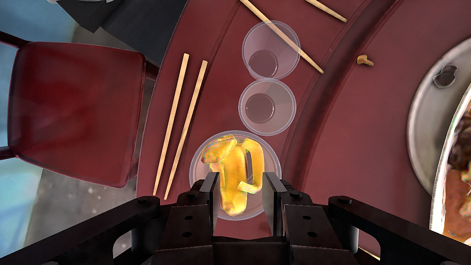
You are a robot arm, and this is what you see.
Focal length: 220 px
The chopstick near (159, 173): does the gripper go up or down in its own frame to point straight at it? Down
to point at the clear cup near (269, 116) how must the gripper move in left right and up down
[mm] 49mm to the right, then 39mm up
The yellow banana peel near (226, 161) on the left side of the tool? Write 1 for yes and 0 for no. 1
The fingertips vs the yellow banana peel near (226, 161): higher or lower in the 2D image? Lower
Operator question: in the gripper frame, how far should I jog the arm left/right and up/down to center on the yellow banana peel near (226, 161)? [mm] 16mm to the left, then 27mm down
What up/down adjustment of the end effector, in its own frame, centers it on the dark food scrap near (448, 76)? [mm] 93mm up
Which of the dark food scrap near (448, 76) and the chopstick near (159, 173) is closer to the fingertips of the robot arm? The chopstick
